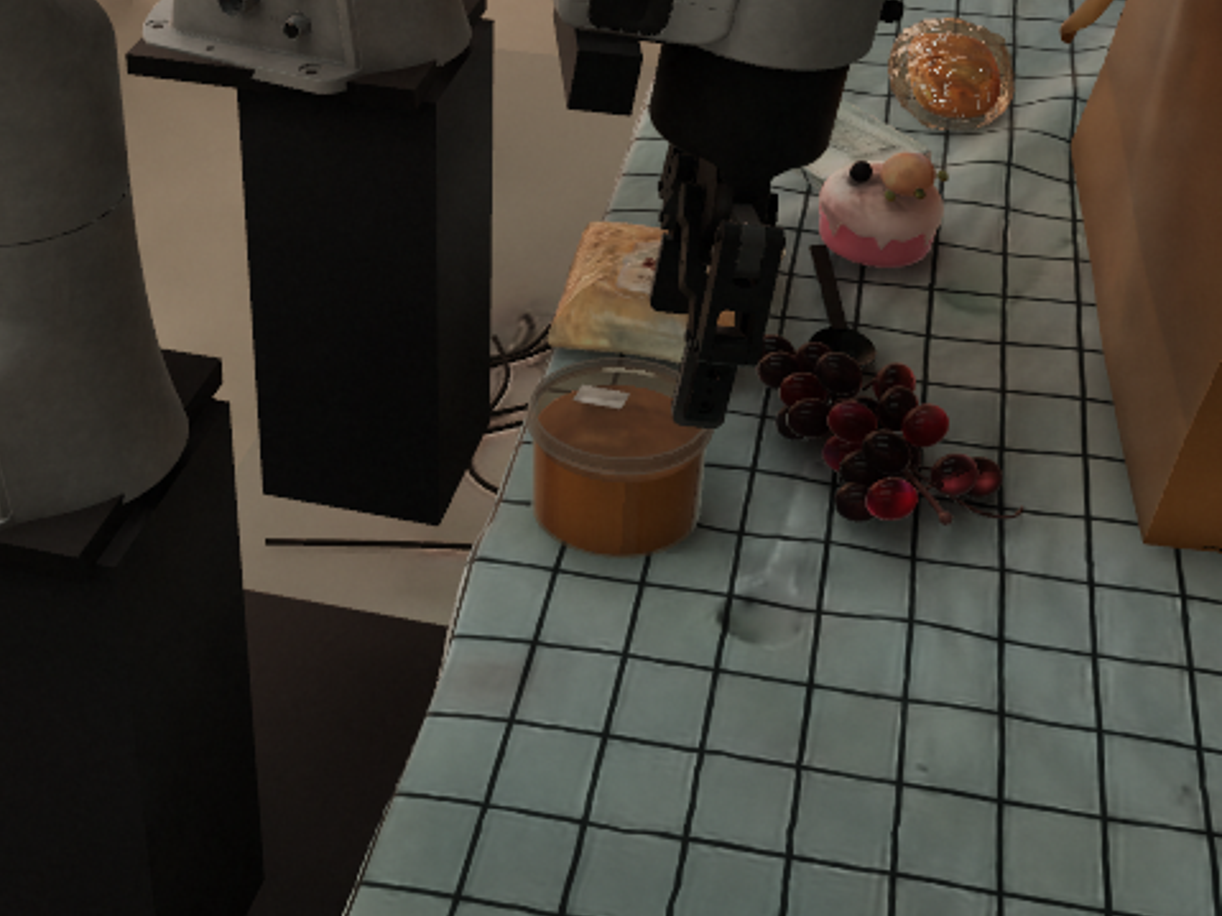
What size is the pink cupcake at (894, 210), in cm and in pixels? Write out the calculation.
True span ≈ 6.8 cm
Edge pixels: (818, 210), (943, 210)
Span in pixels = 943 - 818 = 125 px
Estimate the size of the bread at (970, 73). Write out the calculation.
True span ≈ 7.6 cm
Edge pixels: (890, 73), (1015, 73)
Span in pixels = 1015 - 890 = 125 px
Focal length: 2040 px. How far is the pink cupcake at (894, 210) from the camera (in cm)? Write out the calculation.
Depth = focal length · true span / span in pixels = 2040 · 6.8 / 125 = 111.0 cm
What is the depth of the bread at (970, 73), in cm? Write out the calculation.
Depth = focal length · true span / span in pixels = 2040 · 7.6 / 125 = 124.0 cm
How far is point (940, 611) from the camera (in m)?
0.887
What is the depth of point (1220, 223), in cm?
89.9
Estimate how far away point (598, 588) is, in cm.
90.4
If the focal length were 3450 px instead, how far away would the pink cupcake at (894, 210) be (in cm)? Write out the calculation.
Depth = focal length · true span / span in pixels = 3450 · 6.8 / 125 = 187.7 cm
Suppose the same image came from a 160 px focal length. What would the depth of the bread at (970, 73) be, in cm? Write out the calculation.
Depth = focal length · true span / span in pixels = 160 · 7.6 / 125 = 9.7 cm
